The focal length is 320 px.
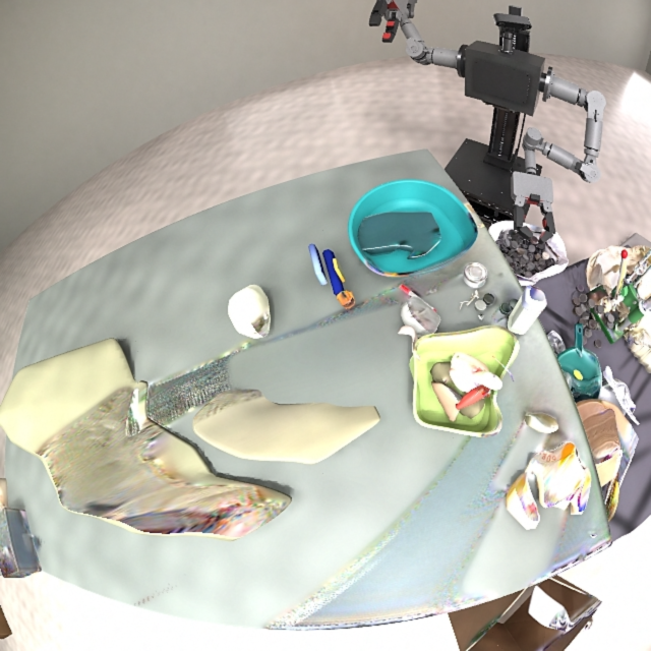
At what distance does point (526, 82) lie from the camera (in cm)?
84.0

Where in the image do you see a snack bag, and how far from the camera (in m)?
(551, 473), 0.582 m

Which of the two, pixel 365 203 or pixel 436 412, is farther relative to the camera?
pixel 365 203

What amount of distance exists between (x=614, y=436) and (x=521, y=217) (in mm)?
842

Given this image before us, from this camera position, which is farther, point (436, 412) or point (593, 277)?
point (593, 277)

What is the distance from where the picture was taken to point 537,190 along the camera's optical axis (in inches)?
39.57

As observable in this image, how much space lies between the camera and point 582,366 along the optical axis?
81.9 cm

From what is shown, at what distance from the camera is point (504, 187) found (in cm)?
143.5

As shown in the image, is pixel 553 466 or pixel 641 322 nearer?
pixel 553 466

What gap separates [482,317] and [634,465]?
2.671 feet

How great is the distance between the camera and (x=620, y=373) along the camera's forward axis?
2.667 feet

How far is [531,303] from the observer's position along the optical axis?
655 millimetres

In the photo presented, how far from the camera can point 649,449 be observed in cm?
66.7

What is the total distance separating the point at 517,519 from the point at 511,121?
1.76 m

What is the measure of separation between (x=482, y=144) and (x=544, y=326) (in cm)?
130.3

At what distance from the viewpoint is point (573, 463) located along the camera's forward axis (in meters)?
0.57

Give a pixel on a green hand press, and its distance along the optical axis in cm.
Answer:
[639, 307], 69.8 cm

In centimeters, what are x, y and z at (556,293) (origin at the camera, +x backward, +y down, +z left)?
(-100.2, -12.2, -87.8)

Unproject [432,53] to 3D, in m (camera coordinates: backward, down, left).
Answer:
(-1.026, -1.218, -0.480)
